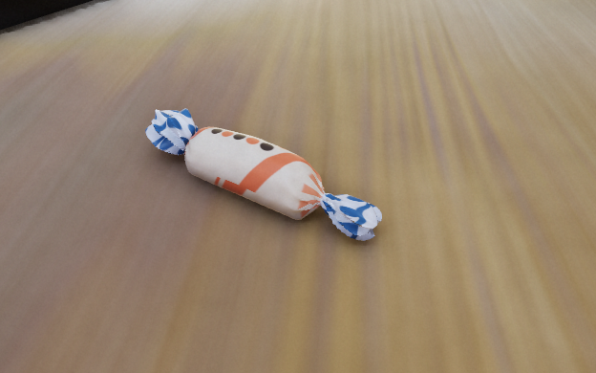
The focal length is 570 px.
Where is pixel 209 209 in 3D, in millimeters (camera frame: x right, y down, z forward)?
(-23, 6, 147)

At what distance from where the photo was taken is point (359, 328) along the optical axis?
0.398 feet

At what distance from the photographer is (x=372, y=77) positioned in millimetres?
227

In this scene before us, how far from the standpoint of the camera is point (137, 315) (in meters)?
0.117

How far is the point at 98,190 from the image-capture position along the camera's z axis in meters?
0.148

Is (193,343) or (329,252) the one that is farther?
(329,252)

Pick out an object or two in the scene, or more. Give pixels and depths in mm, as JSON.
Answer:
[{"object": "candy", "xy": [259, 163], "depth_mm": 141}]

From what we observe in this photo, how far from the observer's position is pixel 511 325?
0.127 metres

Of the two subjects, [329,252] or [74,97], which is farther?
[74,97]

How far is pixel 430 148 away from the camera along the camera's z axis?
7.32 inches

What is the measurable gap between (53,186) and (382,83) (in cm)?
13.1

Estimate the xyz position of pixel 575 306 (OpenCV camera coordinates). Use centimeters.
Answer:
(6.2, 2.7, 13.4)

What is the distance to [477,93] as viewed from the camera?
0.226 m

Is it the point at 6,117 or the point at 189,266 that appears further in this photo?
the point at 6,117

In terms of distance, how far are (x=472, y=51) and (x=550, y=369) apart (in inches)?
7.01

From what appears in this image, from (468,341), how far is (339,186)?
0.057 metres

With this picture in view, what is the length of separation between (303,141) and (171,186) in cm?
4.8

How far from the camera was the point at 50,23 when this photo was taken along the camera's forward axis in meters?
0.241
